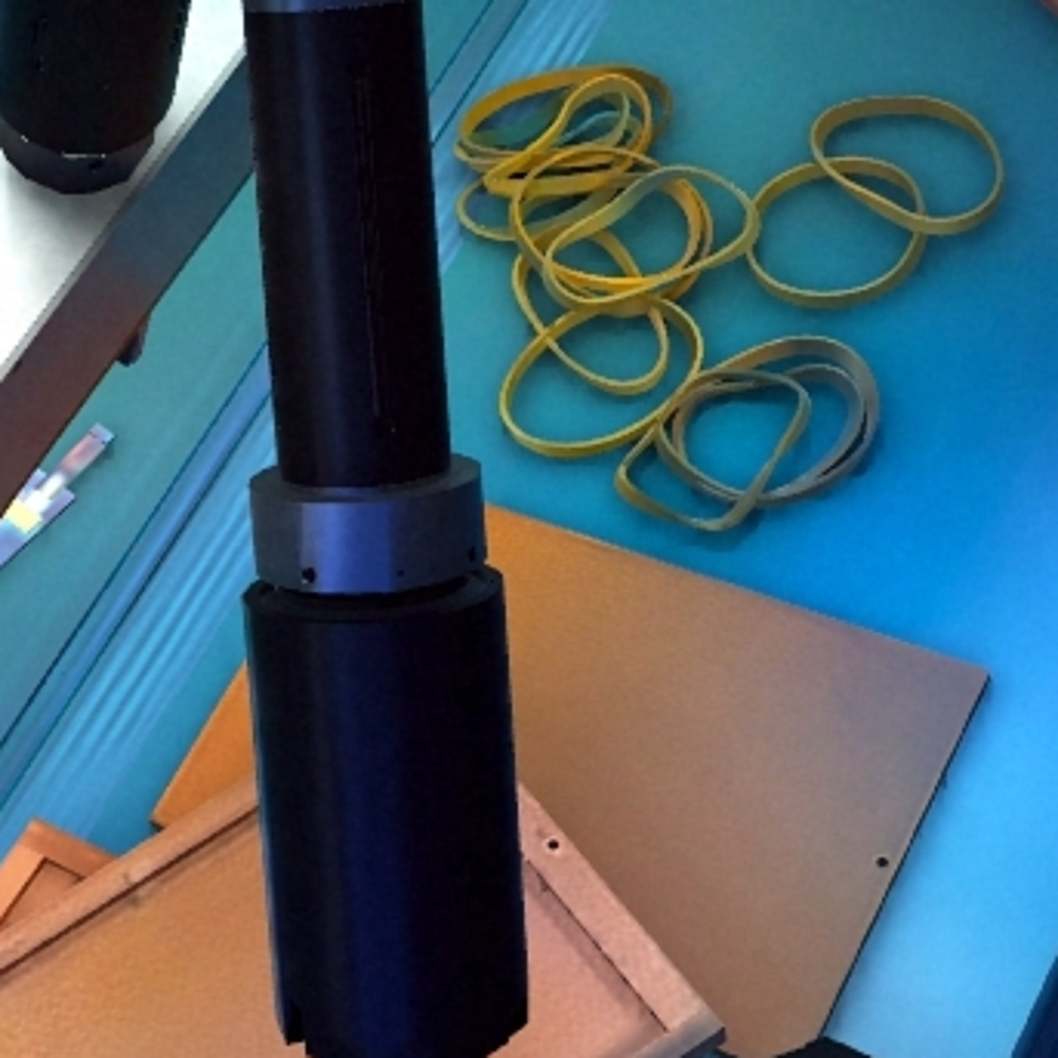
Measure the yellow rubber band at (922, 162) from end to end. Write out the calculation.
Physical span ≈ 8.0 cm
Edges: (824, 113), (998, 200)
Apparent span = √((998 − 824)² + (200 − 113)²) = 195 px
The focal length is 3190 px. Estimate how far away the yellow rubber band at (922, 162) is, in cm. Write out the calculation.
Distance from the camera = focal length × physical span ÷ apparent span = 3190 × 8.0 ÷ 195 = 130.9 cm
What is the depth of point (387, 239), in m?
0.61
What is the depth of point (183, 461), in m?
1.25
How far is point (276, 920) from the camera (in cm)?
65.2
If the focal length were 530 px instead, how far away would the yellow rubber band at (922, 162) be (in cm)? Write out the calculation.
Distance from the camera = focal length × physical span ÷ apparent span = 530 × 8.0 ÷ 195 = 21.7 cm
